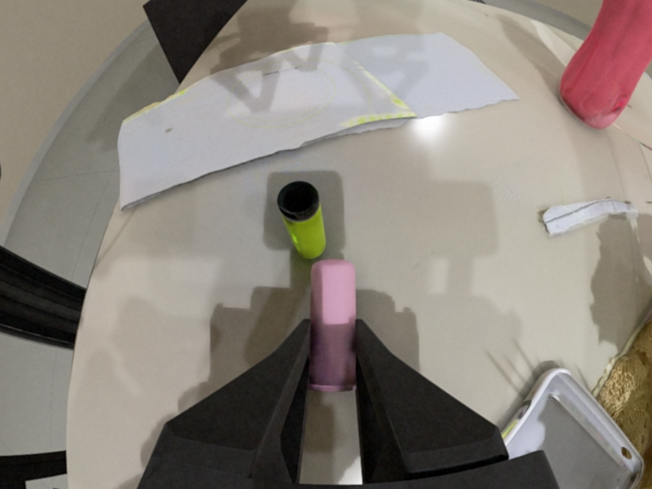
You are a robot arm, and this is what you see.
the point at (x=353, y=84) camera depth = 0.209 metres
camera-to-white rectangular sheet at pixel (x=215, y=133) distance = 0.196 metres
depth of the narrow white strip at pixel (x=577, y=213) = 0.155 metres
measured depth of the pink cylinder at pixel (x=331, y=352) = 0.098 metres
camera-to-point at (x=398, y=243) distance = 0.158 metres
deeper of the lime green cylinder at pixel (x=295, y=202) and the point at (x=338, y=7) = the point at (x=338, y=7)
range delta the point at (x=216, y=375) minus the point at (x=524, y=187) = -0.035 metres
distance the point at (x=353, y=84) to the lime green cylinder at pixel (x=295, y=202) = 0.139 metres
